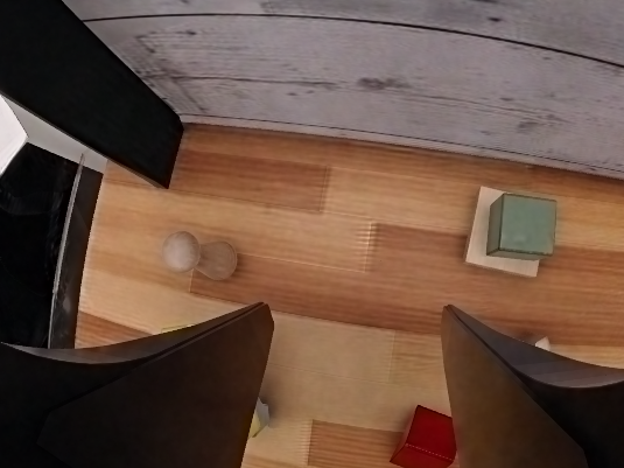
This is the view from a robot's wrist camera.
**What's the depth of the wooden square at pixel x=481, y=259 in this frame? Tell me briefly.**
About 8.6 inches.

**Tell me the distance between the red block at pixel x=432, y=433 and the green block at pixel x=523, y=232. Tell me briefly.**
Somewhere around 4.7 inches.

**the depth at the point at x=423, y=333? Answer in a sentence.**
The camera is 9.0 inches from the point at x=423, y=333.

**What is the distance between the camera and the green block at pixel x=523, y=232? Tell me briefly.**
About 7.3 inches.

**How far does the camera sit from the point at x=301, y=154? Answer in a sentence.**
Its depth is about 10.1 inches.

